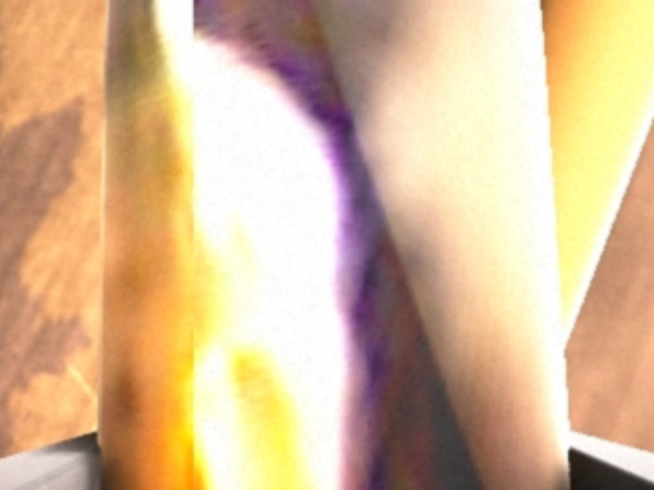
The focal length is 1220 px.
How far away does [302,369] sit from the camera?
8.0cm

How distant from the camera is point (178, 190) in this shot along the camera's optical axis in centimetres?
8.6

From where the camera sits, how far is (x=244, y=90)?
0.085 m

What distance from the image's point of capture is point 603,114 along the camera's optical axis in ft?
0.526

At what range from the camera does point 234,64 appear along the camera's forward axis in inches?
3.37

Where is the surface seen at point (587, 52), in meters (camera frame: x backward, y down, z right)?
(-0.161, -0.025, 0.034)

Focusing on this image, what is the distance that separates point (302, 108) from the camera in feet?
0.275

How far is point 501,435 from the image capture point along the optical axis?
0.272 ft

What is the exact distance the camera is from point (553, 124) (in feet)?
0.521

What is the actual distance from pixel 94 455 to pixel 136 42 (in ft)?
0.101

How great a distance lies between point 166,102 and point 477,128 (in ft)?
0.074

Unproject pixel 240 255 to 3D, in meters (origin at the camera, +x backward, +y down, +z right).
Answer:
(-0.083, 0.001, -0.006)

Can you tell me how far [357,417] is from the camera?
7.9 centimetres

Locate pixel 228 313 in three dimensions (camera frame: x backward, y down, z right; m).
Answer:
(-0.082, 0.005, -0.007)

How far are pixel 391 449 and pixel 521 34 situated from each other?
0.112 feet

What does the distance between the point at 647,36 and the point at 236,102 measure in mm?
95
